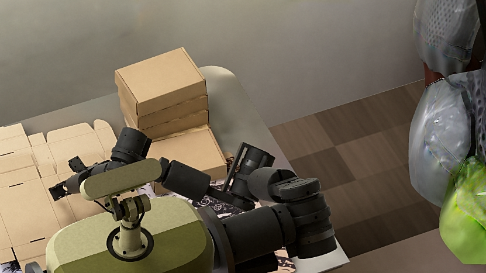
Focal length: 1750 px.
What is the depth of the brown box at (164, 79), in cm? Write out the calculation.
Actual size ~ 19.5 cm
Opposite edges: (123, 95), (198, 68)
Apparent size = sqrt((198 - 123)**2 + (95 - 68)**2) = 80 px
Depth = focal length * actual size / apparent size = 1750 * 19.5 / 80 = 426.6 cm
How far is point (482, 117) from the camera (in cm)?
465.3
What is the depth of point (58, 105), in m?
4.87
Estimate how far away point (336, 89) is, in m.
5.34
